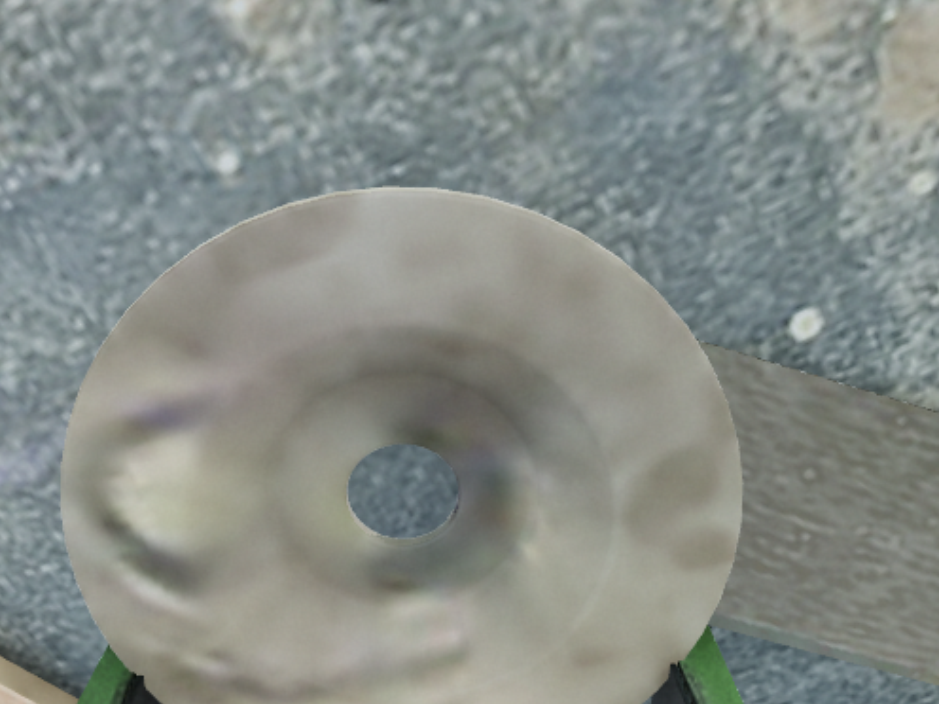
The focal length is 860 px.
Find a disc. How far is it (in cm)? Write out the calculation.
Pixel: (602, 468)
Endpoints: (60, 489), (741, 489)
Size in pixels = 741 - 60 = 681 px
True size ≈ 9.8 cm
Distance = focal length * true size / size in pixels = 860 * 9.8 / 681 = 12.4 cm
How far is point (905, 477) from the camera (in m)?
0.19
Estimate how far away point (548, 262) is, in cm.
11.1
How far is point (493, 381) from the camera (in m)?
0.12
